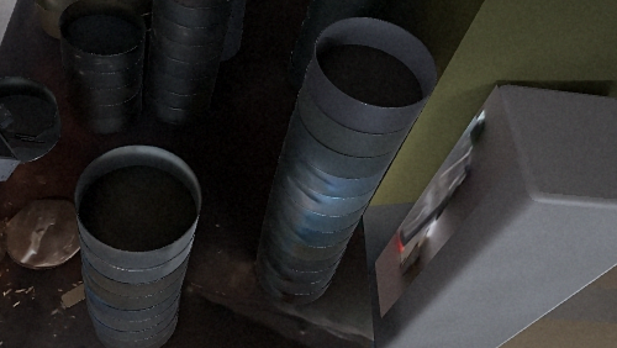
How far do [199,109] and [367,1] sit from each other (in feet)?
1.449

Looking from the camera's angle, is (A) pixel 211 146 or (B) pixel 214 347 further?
(A) pixel 211 146

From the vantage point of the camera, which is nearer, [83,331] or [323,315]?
[83,331]

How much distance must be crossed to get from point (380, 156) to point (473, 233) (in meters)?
0.386

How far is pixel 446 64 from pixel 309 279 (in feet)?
1.455

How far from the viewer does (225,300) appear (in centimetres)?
115.7

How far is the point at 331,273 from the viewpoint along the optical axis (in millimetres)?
1118

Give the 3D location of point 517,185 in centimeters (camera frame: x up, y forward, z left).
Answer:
(-1.8, 95.5, -33.1)

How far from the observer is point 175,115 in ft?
4.389

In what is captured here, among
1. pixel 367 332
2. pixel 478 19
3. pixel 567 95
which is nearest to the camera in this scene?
pixel 478 19

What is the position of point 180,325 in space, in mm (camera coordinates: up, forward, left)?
(-280, 1112, 237)

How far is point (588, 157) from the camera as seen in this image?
0.980m

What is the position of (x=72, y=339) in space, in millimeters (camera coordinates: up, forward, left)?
(-293, 1057, 418)

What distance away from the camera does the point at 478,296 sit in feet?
4.010

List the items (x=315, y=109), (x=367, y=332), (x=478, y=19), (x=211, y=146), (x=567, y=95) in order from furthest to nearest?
(x=211, y=146)
(x=367, y=332)
(x=567, y=95)
(x=478, y=19)
(x=315, y=109)

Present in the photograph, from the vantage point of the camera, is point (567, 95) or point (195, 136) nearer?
point (567, 95)

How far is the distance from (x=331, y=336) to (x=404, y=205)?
1.224 feet

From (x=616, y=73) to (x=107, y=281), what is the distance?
3.117ft

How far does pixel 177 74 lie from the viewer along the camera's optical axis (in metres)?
1.231

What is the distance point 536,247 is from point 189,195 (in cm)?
61.2

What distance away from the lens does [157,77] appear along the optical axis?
126.2 cm

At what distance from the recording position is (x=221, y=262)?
47.21 inches

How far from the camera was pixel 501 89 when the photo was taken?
1.037 m
